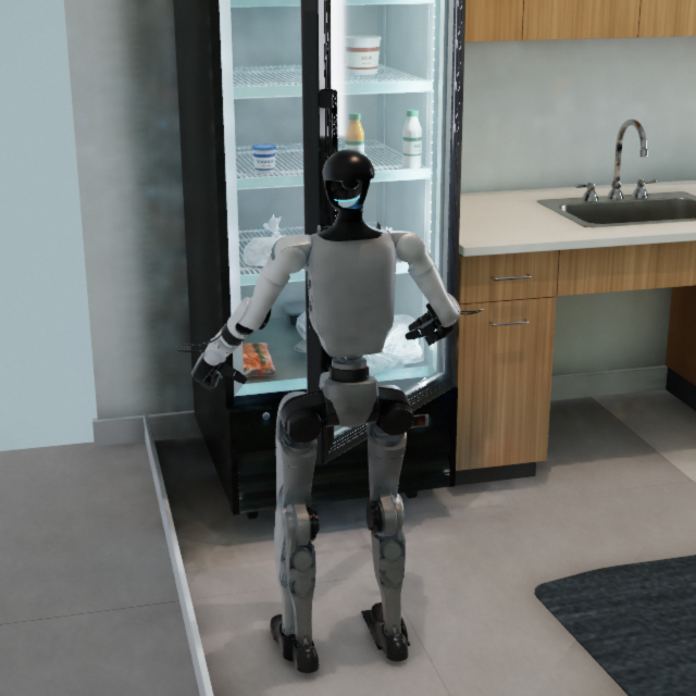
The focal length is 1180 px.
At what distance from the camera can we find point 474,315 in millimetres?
3738

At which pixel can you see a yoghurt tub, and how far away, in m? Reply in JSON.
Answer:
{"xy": [261, 163], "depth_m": 3.454}

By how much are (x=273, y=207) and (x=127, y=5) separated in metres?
0.819

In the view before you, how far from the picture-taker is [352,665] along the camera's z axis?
3.037 m

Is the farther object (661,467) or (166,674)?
(661,467)

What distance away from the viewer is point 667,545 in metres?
3.626

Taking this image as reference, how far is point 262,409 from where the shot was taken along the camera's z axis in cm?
350.1

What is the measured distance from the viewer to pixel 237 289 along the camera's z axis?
3.441 m

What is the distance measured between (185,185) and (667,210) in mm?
1748

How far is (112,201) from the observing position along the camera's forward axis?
409.0 cm

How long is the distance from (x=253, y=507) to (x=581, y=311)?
174.3 centimetres

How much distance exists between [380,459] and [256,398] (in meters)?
0.678

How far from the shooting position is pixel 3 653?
121.80 inches

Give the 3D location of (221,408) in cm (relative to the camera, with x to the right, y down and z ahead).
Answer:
(-39.1, 18.6, 362.5)

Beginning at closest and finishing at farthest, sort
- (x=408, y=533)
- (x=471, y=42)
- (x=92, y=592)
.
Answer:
(x=92, y=592)
(x=408, y=533)
(x=471, y=42)

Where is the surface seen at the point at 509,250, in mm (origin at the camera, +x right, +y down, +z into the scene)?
(503, -303, 3665)

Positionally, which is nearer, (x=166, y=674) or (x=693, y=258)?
(x=166, y=674)

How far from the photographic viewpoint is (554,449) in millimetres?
4305
